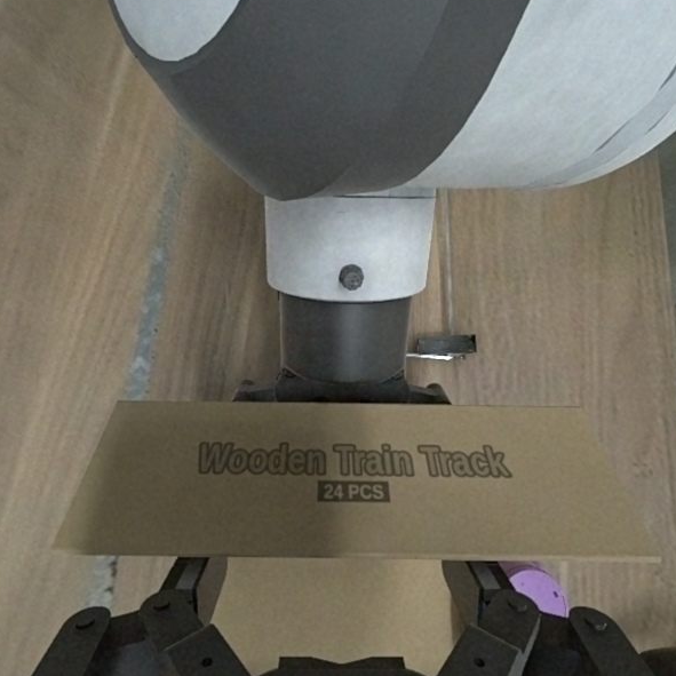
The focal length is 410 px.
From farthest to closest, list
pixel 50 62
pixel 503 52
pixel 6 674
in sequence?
pixel 50 62
pixel 6 674
pixel 503 52

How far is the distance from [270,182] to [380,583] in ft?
1.060

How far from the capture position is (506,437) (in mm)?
160

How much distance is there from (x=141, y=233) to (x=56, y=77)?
0.698 feet

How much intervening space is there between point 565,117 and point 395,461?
114 millimetres

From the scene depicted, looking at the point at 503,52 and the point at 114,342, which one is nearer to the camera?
the point at 503,52

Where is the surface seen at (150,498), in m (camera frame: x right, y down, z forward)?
(-0.065, 0.055, 0.136)

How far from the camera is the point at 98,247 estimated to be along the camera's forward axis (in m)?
0.379

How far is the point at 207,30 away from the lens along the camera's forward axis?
0.060 metres

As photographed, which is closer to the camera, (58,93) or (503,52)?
(503,52)

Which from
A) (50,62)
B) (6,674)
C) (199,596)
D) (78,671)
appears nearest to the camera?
(78,671)

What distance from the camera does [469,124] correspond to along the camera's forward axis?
0.256 ft

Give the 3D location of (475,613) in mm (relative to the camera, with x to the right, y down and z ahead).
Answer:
(42, 86, 125)

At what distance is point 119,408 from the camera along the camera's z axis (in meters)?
0.161

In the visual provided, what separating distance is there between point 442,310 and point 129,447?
0.294 m

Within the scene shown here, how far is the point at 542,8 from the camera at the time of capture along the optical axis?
0.063 metres

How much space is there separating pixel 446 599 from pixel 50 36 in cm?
67.7

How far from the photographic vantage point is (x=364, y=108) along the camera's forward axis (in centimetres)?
6.2

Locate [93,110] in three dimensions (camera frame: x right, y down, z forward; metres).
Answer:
(-0.255, -0.235, 0.419)

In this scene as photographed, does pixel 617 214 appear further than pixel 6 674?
Yes

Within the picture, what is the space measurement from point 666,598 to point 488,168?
1.297 ft

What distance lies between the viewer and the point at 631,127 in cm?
11.7

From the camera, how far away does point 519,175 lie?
0.120m
